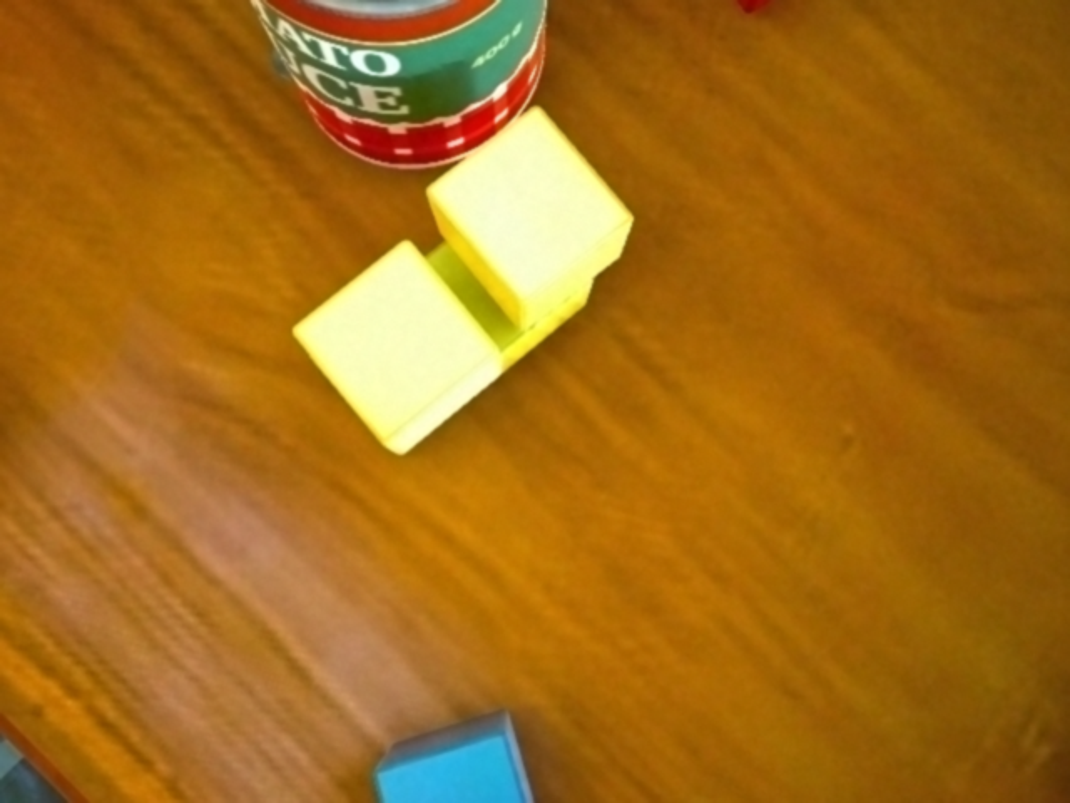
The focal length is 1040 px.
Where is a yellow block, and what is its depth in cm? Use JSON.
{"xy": [390, 372], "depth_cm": 19.9}
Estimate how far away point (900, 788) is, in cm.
24.8
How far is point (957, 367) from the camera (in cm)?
26.0
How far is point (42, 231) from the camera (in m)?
0.26
